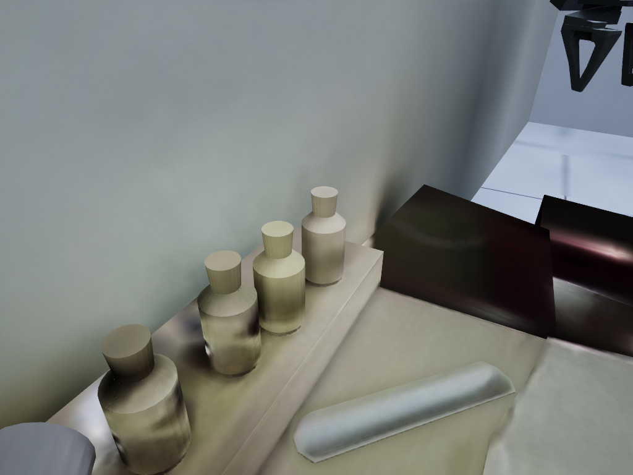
The z-distance from the camera to the small bottle at (144, 433) is 13.1cm.
Between the surface at (497, 370) and the surface at (443, 283), the one more in the foreground is the surface at (497, 370).
Of the two, the surface at (445, 372) and the surface at (560, 451), the one nearest the camera is the surface at (560, 451).
Checking the surface at (237, 320) against the surface at (411, 227), the farther from the camera turns out to be the surface at (411, 227).
From the surface at (445, 372) to the small bottle at (144, 433) it is 14.8cm.
From where the picture was taken, the surface at (580, 432) is about 18.7cm away.
Going straight from the surface at (580, 432) to the surface at (443, 283) covers 19.9cm.
